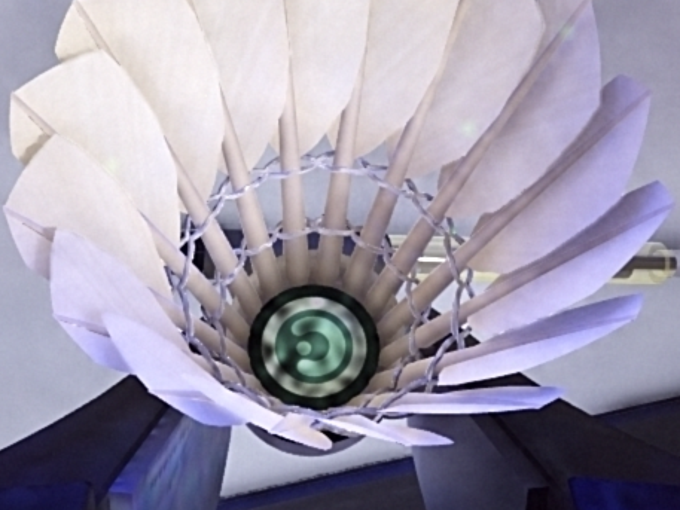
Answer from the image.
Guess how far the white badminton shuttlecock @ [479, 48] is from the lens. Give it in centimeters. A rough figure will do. 13
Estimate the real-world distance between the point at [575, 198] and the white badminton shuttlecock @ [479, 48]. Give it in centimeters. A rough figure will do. 2
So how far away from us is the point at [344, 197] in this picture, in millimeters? 158
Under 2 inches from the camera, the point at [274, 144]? No
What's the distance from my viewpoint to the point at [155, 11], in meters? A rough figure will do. 0.13
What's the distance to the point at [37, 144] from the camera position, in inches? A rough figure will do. 5
